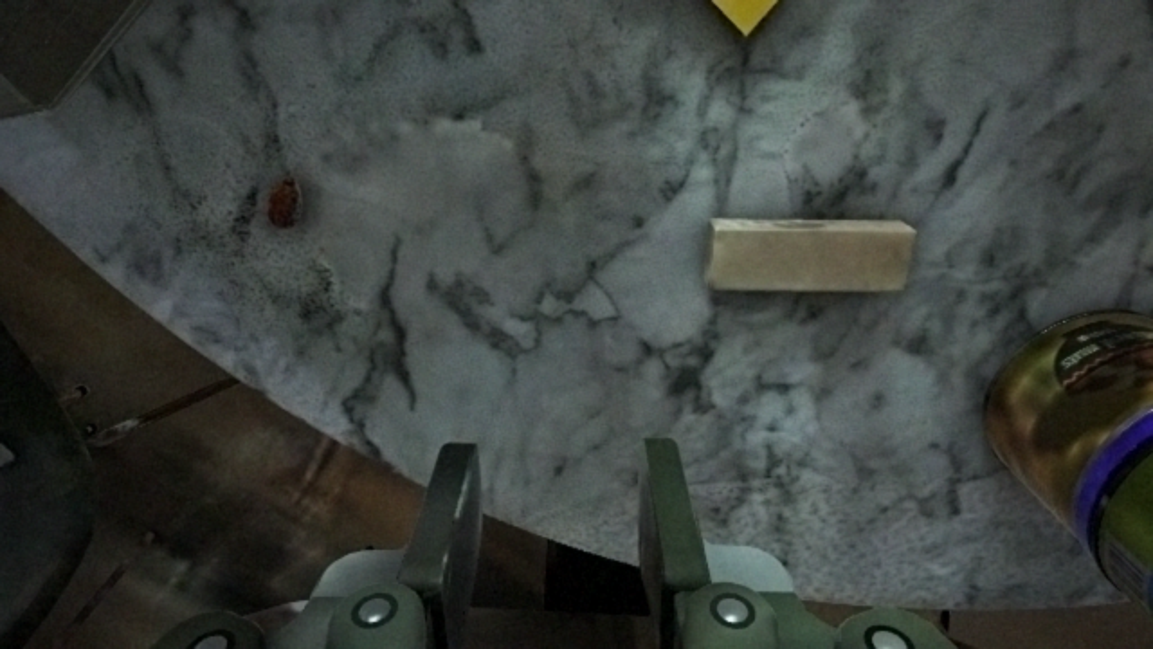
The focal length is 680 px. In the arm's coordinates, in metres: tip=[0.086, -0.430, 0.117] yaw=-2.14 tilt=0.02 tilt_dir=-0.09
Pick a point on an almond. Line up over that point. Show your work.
Almond: at (289, 204)
Where the gripper would land: (572, 248)
Error right in the image ≈ -0.107 m
Error up in the image ≈ 0.019 m
Image right, in the arm's axes = (cos(yaw), sin(yaw)) = (cos(-2.14), sin(-2.14)) = (-0.539, -0.842)
Image up, in the arm's axes = (-sin(yaw), cos(yaw)) = (0.842, -0.539)
Move = error right · image right + error up · image up = -0.107 · (-0.539, -0.842) + 0.019 · (0.842, -0.539) = (0.074, 0.080) m
Target = tip + move = (0.086, -0.430) + (0.074, 0.080) = (0.160, -0.350) m
Distance to move = √(0.074² + 0.080²) = 0.109 m
Lined up before moving (within 0.02 m)? 0.109 ≥ 0.02, so no
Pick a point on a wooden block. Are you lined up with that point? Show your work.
Wooden block: at (759, 267)
Where the gripper would land: (572, 248)
Error right in the image ≈ 0.071 m
Error up in the image ≈ -0.003 m
Image right, in the arm's axes = (cos(yaw), sin(yaw)) = (cos(-2.14), sin(-2.14)) = (-0.539, -0.842)
Image up, in the arm's axes = (-sin(yaw), cos(yaw)) = (0.842, -0.539)
Move = error right · image right + error up · image up = 0.071 · (-0.539, -0.842) + (-0.003) · (0.842, -0.539) = (-0.041, -0.058) m
Target = tip + move = (0.086, -0.430) + (-0.041, -0.058) = (0.045, -0.488) m
Distance to move = √((-0.041)² + (-0.058)²) = 0.071 m
Lined up (within 0.02 m)? 0.071 ≥ 0.02, so no
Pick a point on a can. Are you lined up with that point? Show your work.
Can: at (1094, 366)
Where the gripper would land: (572, 248)
Error right in the image ≈ 0.196 m
Error up in the image ≈ -0.035 m
Image right, in the arm's axes = (cos(yaw), sin(yaw)) = (cos(-2.14), sin(-2.14)) = (-0.539, -0.842)
Image up, in the arm's axes = (-sin(yaw), cos(yaw)) = (0.842, -0.539)
Move = error right · image right + error up · image up = 0.196 · (-0.539, -0.842) + (-0.035) · (0.842, -0.539) = (-0.135, -0.146) m
Target = tip + move = (0.086, -0.430) + (-0.135, -0.146) = (-0.049, -0.576) m
Distance to move = √((-0.135)² + (-0.146)²) = 0.199 m
Lined up (within 0.02 m)? 0.199 ≥ 0.02, so no
